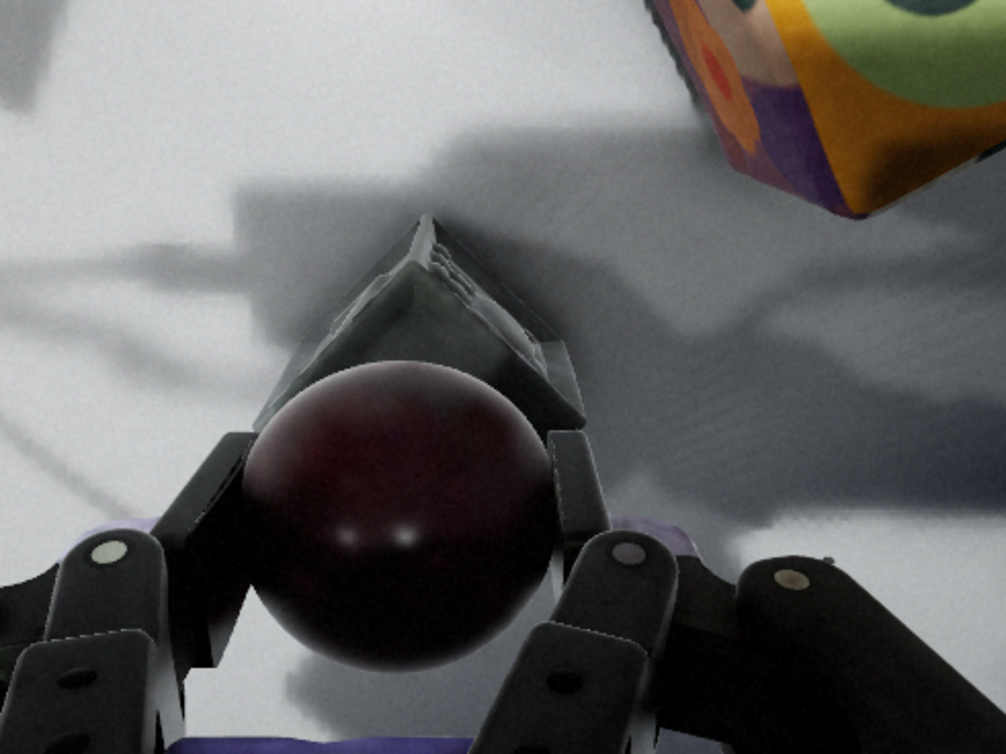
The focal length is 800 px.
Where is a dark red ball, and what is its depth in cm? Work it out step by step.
Position in the image: (396, 482)
Endpoints: (397, 361), (397, 673)
Size in the image = 673 − 361 = 312 px
Physical size ≈ 4.7 cm
Distance = focal length × physical size ÷ size in the image = 800 × 4.7 ÷ 312 = 12.1 cm
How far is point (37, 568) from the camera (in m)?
0.254
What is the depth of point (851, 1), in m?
0.127
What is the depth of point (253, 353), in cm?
22.9
